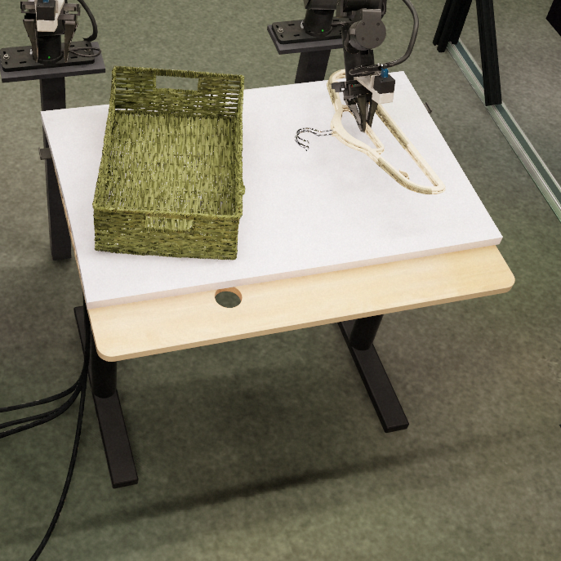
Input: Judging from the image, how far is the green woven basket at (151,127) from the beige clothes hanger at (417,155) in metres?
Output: My estimate is 0.53 meters.
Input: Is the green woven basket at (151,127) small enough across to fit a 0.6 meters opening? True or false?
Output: true
